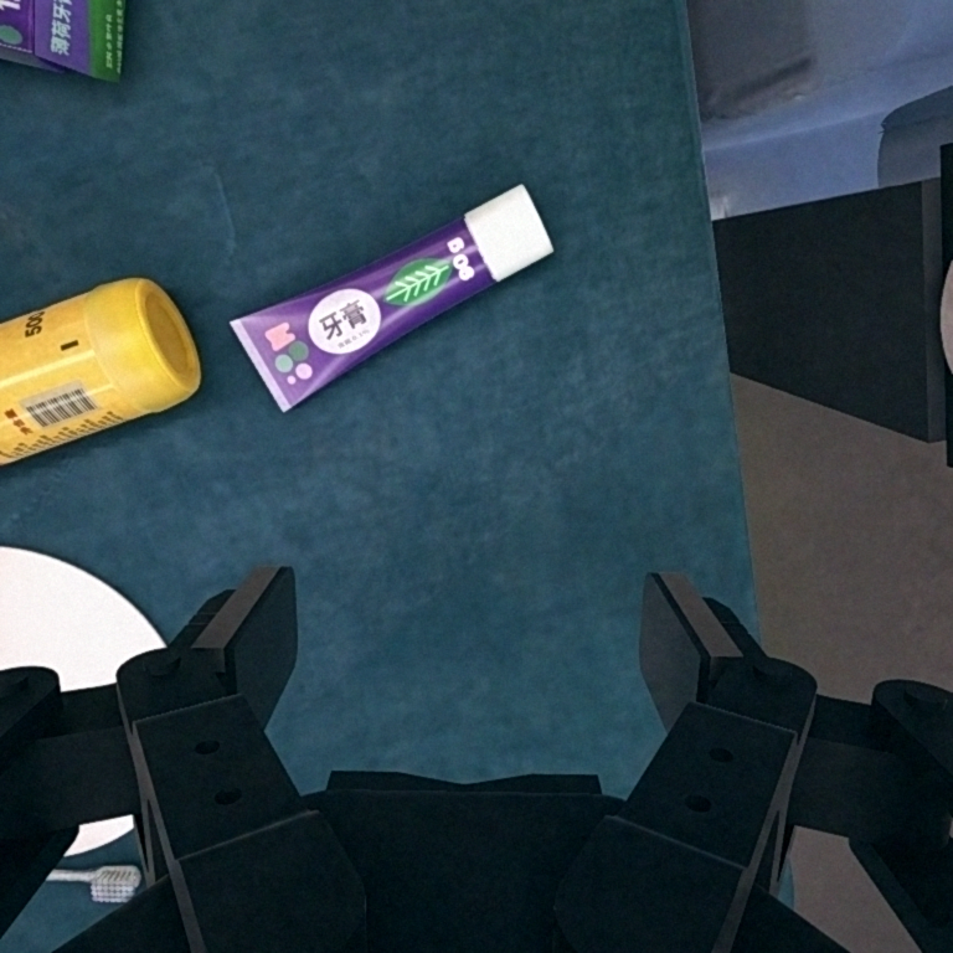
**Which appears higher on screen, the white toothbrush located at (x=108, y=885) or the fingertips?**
The fingertips

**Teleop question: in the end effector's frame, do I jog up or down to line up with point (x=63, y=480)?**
Down

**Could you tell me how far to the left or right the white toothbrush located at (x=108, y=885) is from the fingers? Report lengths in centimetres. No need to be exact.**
Left 22 cm

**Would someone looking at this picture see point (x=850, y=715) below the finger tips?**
Yes

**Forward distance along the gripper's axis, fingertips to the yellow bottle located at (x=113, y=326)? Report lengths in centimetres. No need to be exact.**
Approximately 19 cm

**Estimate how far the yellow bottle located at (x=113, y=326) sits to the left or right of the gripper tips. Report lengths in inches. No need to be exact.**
Left 6 in

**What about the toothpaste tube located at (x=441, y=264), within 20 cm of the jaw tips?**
No

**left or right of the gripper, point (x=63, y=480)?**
Left

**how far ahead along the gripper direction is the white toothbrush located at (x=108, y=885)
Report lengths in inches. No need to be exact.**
Approximately 9 in

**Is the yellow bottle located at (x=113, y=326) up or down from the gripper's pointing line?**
Up

